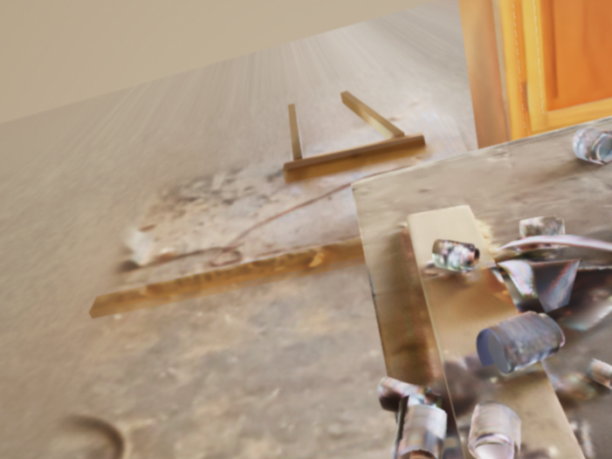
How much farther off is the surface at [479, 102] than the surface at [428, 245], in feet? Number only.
4.5
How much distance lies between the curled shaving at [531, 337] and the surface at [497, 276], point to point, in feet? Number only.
0.3
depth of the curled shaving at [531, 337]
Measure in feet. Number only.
0.9
